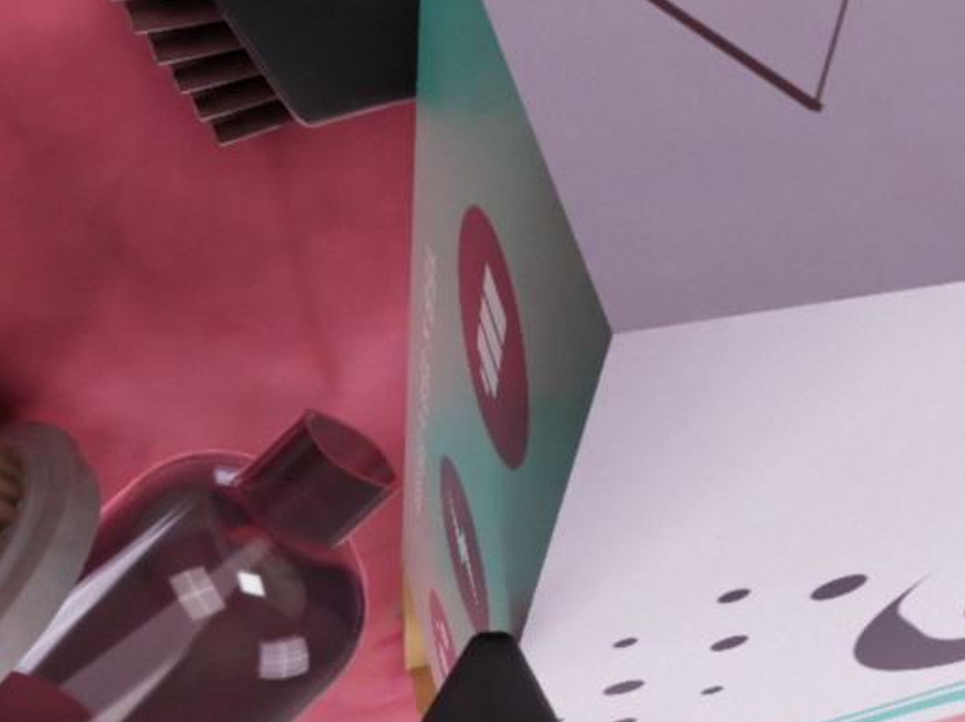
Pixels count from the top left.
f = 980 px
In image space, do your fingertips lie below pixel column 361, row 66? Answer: Yes.
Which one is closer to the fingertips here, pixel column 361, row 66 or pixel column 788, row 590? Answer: Pixel column 788, row 590.
